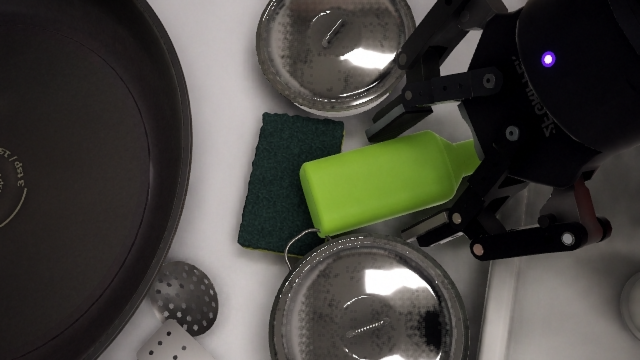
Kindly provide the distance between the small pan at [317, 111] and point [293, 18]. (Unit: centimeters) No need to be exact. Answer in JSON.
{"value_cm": 6}

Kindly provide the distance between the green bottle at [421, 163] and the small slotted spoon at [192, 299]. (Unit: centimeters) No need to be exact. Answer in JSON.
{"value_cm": 15}

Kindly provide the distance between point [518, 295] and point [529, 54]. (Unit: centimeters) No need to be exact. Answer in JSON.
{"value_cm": 16}

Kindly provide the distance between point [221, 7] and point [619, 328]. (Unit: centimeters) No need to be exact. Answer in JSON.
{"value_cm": 32}

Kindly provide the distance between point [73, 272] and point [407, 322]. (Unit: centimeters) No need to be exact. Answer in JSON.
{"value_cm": 20}

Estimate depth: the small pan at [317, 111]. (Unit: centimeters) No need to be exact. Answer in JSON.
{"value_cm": 38}

